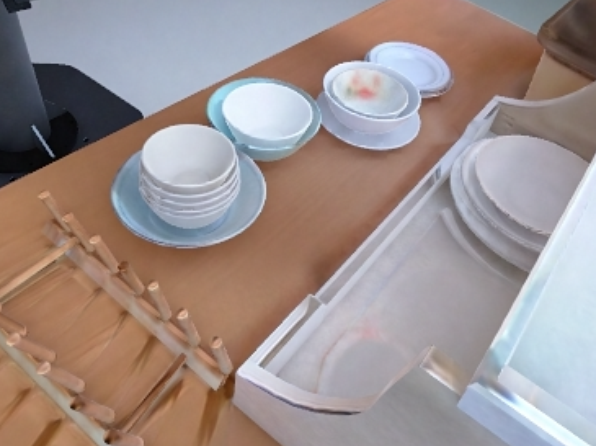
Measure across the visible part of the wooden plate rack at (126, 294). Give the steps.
True size ≈ 12.9 cm
Edges: (26, 371), (130, 267)
Apparent size = √((130 - 26)² + (371 - 267)²) = 147 px
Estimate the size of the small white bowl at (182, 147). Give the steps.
True size ≈ 9.6 cm
Edges: (140, 159), (234, 159)
Apparent size = 234 - 140 = 94 px
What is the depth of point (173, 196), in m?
0.527
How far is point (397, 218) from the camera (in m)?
0.608
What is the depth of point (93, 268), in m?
0.546
